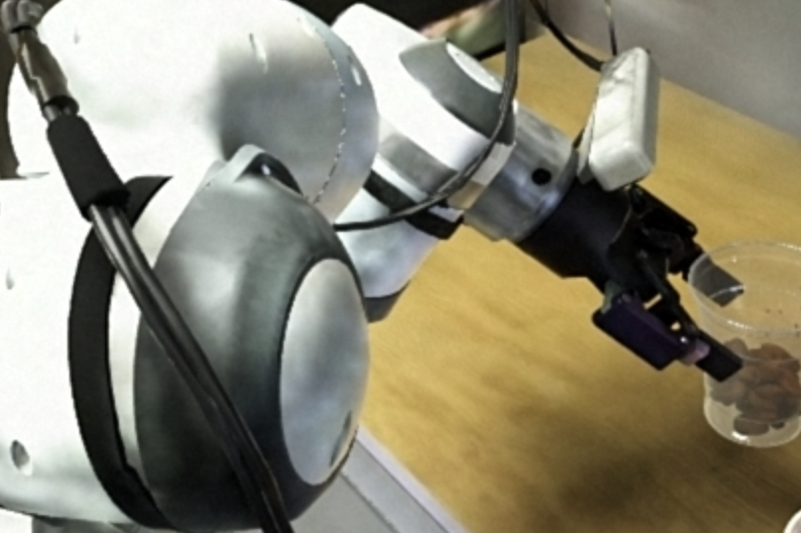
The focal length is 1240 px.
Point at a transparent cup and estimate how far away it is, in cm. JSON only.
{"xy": [782, 365], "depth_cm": 81.6}
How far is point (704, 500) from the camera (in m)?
0.991
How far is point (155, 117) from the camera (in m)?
0.420
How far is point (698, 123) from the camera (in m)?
1.464
